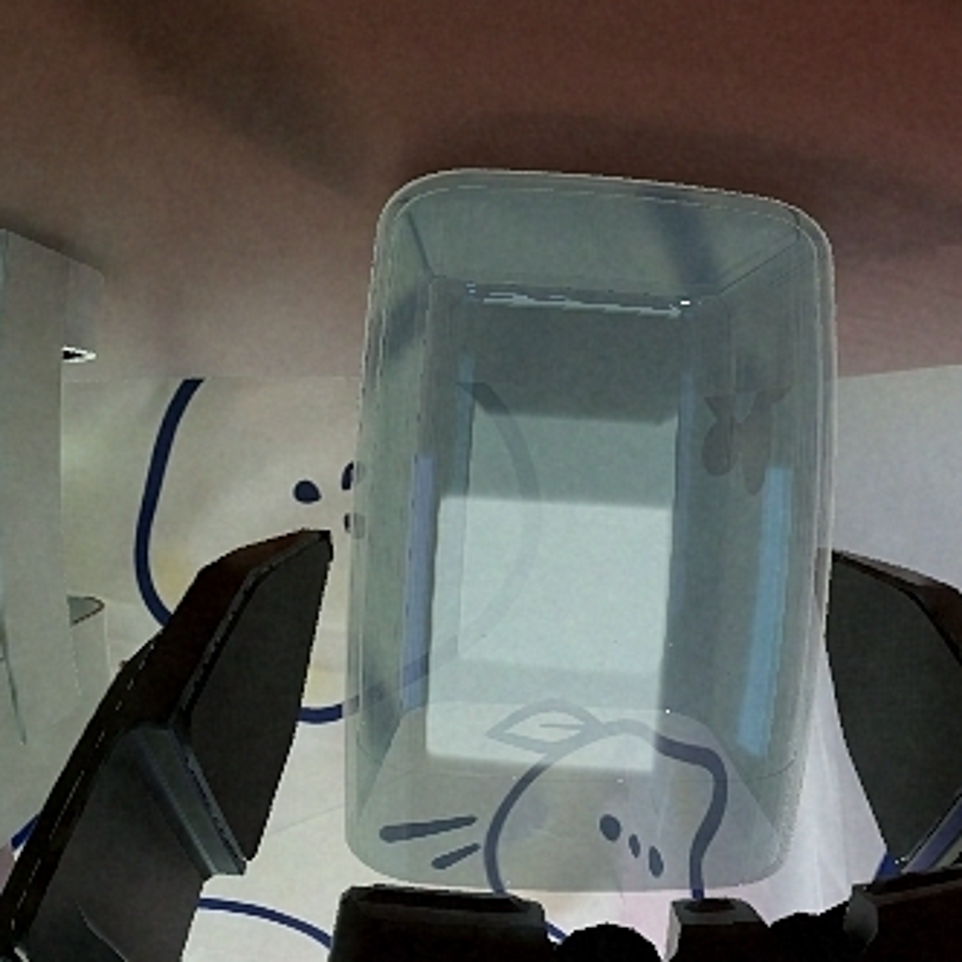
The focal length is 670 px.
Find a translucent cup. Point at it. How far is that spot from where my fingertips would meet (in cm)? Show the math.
Where the fingertips would meet: at (585, 551), depth ≈ 10.7 cm
Translucent cup: at (607, 682), depth ≈ 8.4 cm
Ahead = object depth − fingertip depth = 8.4 − 10.7 = -2.3 cm
Right of the fingertips ≈ 0.1 cm
Down from the fingertips ≈ 1.7 cm
Total distance = √(ahead² + right² + down²) = √((-2.3)² + 0.1² + 1.7²) = 2.9 cm
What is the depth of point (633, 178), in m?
0.082
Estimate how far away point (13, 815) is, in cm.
9.4
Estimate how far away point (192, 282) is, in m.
0.142
